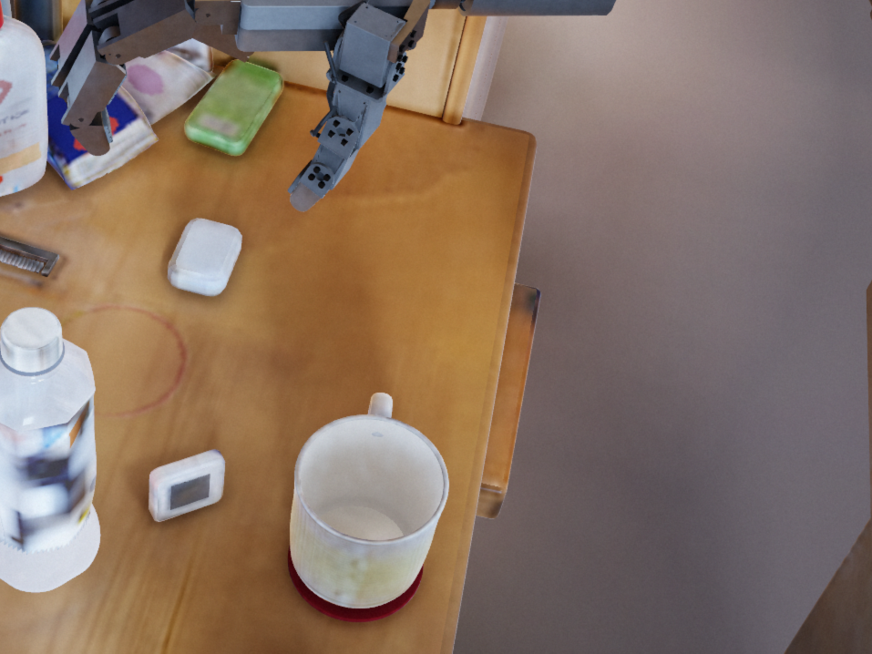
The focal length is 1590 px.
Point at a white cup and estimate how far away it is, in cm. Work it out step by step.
Pixel: (364, 556)
Opposite edges: (328, 602), (393, 419)
Size in the image = sqrt((393 - 328)^2 + (602 - 419)^2) = 194 px
Actual size ≈ 11.2 cm
Distance from the camera = focal length * actual size / size in the image = 1590 * 11.2 / 194 = 91.8 cm
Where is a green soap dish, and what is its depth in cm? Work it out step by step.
Pixel: (256, 89)
Opposite edges: (208, 90), (261, 123)
Size in the image = sqrt((261 - 208)^2 + (123 - 90)^2) = 62 px
Actual size ≈ 4.9 cm
Distance from the camera = focal length * actual size / size in the image = 1590 * 4.9 / 62 = 125.7 cm
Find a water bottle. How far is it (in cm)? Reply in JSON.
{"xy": [40, 428], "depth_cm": 79.7}
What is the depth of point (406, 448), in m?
0.939
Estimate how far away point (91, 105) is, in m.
0.884
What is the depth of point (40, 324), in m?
0.786
